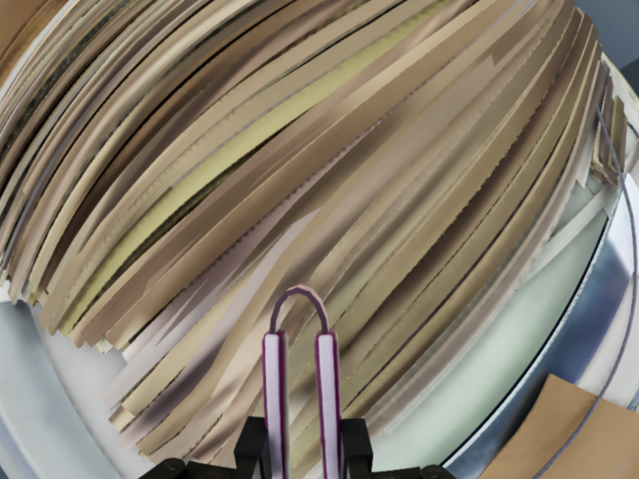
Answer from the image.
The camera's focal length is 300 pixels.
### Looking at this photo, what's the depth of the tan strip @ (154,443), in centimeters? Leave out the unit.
10.4

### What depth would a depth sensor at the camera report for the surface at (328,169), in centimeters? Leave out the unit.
10.3

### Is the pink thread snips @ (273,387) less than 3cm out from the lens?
no

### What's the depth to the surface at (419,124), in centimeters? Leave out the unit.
10.2

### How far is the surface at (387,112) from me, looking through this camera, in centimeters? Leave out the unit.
10.4

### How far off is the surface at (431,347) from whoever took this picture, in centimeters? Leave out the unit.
11.0

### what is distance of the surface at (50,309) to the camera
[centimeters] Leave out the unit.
10.1

